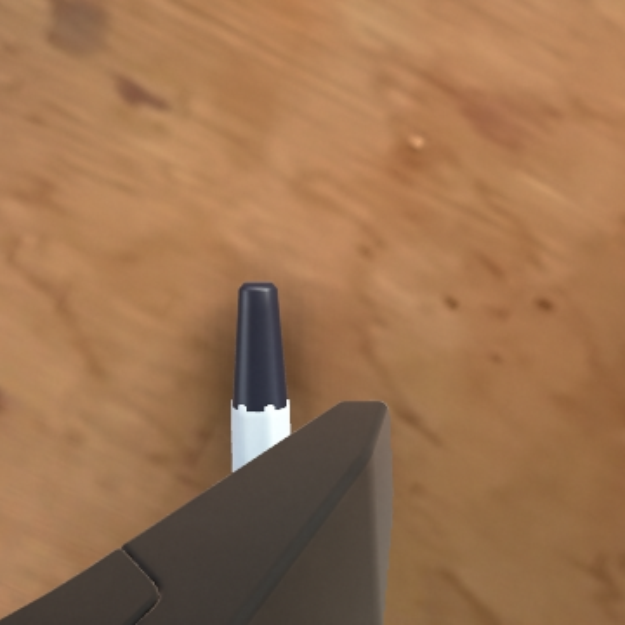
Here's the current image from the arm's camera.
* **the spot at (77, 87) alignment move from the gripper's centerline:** Left by 6.8 cm; up by 1.5 cm
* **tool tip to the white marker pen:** 7.7 cm
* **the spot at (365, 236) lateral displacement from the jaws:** Left by 2.9 cm
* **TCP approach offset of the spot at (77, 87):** 7.5 cm
